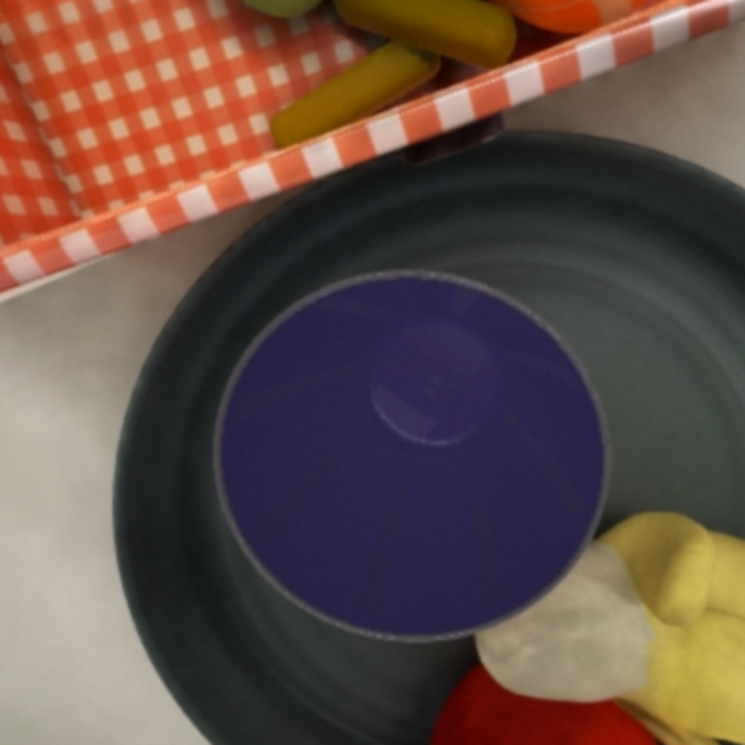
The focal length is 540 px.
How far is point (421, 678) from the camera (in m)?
0.22
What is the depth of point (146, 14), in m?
0.16
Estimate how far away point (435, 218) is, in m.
0.17
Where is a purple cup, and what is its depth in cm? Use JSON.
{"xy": [478, 423], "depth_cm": 18.6}
